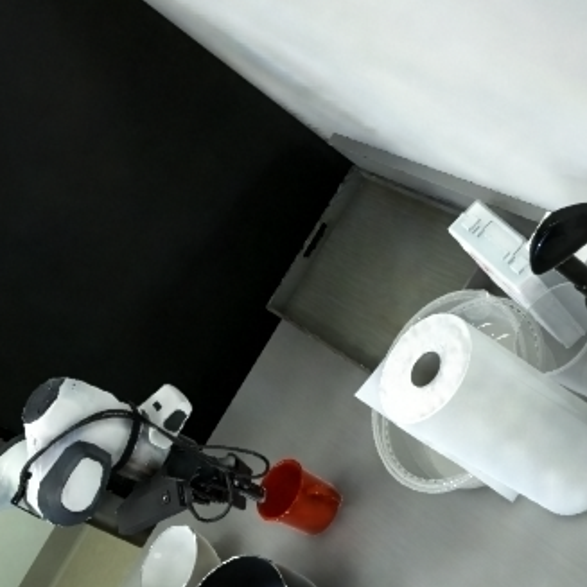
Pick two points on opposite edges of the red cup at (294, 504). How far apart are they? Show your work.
Real span ≈ 8.0 cm
Edges: (281, 523), (314, 476)
Span in the image = sqrt((314 - 281)^2 + (523 - 476)^2) = 57 px
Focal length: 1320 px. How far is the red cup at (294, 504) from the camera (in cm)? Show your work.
Depth = focal length * real span / span in the image = 1320 * 8.0 / 57 = 185.3 cm
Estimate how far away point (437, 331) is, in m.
1.380
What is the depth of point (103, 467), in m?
1.636
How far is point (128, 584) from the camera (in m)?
2.143
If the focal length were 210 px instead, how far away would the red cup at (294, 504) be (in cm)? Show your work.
Depth = focal length * real span / span in the image = 210 * 8.0 / 57 = 29.5 cm
